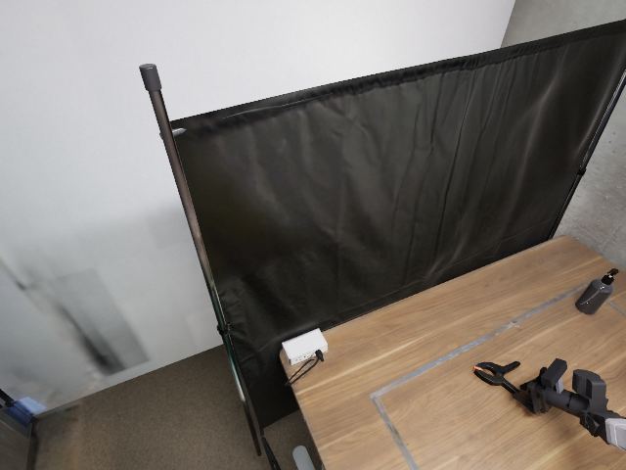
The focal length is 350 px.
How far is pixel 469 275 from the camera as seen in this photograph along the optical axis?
1.472 m

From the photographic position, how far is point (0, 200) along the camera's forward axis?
1204 millimetres

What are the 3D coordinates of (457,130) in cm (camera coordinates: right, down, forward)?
(39.9, -28.8, 96.5)

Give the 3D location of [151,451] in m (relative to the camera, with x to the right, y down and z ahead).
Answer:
(-0.814, 1.090, 1.753)

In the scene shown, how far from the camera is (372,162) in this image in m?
0.889

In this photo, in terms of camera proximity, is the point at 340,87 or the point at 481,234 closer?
the point at 340,87

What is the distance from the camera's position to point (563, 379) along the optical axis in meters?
1.129

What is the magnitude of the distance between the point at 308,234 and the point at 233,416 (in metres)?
1.430

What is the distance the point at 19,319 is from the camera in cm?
150.5

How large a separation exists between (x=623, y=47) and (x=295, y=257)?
4.122ft

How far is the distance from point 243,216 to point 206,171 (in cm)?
14.5

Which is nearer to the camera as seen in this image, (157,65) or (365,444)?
(365,444)

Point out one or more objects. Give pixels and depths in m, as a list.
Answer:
- big clip (498, 369): 1.132 m
- white power outlet box (311, 348): 1.166 m
- soap dispenser (594, 303): 1.276 m

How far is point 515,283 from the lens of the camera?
56.64 inches

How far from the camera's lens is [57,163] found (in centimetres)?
120.9

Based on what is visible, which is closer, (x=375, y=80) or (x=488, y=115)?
(x=375, y=80)

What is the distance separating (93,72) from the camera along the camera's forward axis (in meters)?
1.101

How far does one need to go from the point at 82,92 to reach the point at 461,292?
1.531 meters
